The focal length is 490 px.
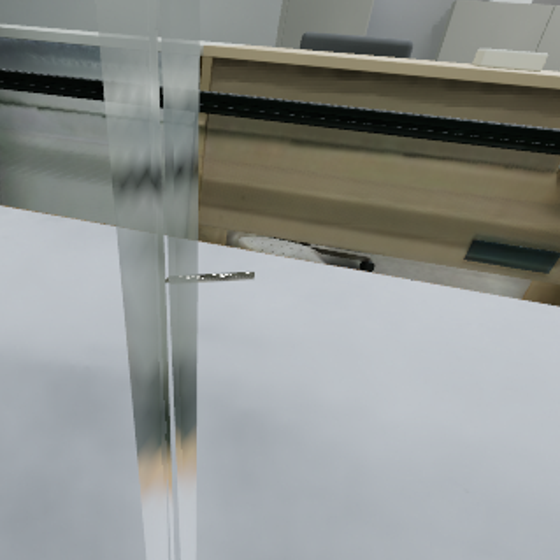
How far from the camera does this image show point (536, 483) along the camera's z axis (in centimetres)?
28.9

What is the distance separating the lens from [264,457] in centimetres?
26.1

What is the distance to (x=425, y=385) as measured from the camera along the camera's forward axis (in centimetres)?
36.7

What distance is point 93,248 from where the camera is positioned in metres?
0.507

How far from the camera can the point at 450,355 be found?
417mm

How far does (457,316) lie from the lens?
0.490m

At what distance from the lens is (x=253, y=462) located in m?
0.255

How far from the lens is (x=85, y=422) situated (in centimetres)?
25.6

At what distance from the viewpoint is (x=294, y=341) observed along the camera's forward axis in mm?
394
